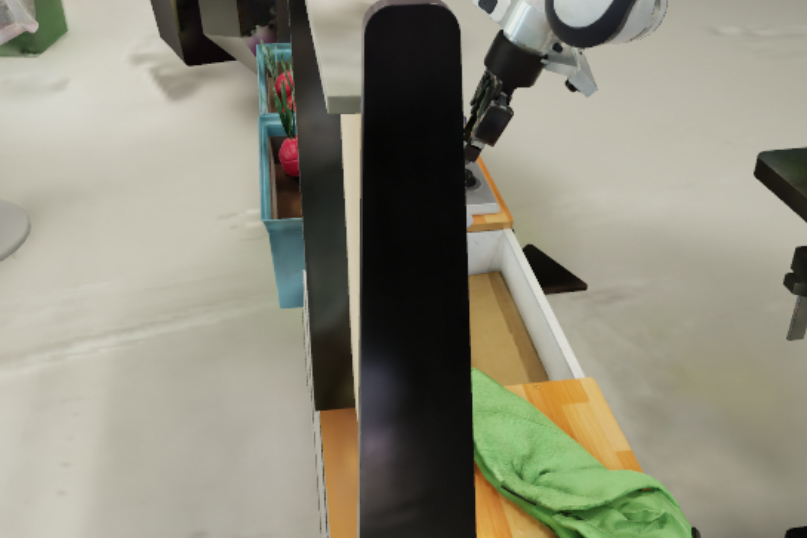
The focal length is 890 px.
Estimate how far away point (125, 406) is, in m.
1.739
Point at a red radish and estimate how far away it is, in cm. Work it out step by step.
Pixel: (288, 160)
Edge pixels: (282, 80), (291, 176)
Apparent size = √((291 - 282)² + (176 - 80)²) = 96 px
True size ≈ 11.2 cm
Depth = focal length · true size / apparent size = 890 · 11.2 / 96 = 103.8 cm
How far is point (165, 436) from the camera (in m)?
1.667
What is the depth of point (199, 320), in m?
1.975
